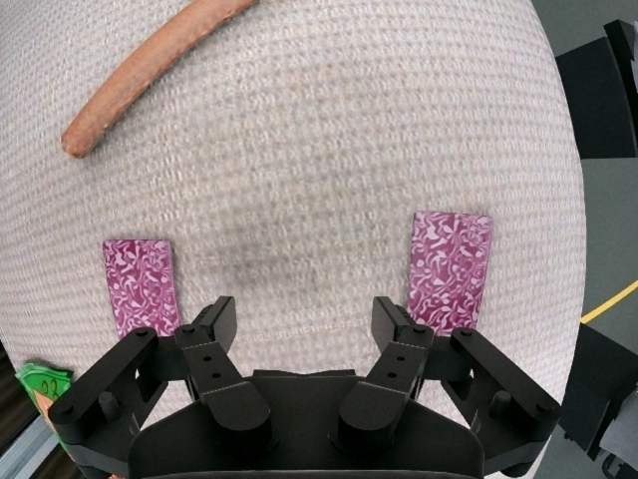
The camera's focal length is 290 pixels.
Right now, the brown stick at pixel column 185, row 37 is 174 mm from the gripper tips.
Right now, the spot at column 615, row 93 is 394 mm from the gripper tips.
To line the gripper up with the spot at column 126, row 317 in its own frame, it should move 130 mm to the left and 22 mm down.
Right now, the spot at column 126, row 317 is 135 mm from the gripper tips.
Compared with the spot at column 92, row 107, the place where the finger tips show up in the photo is lower.
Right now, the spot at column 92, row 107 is 180 mm from the gripper tips.
